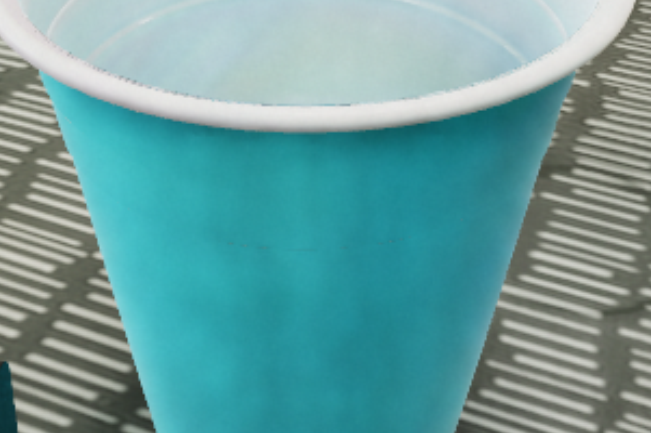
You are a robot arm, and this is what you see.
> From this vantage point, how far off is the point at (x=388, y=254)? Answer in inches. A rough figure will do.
6 inches
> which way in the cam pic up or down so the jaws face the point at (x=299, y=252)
up
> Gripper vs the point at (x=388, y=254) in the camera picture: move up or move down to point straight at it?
up
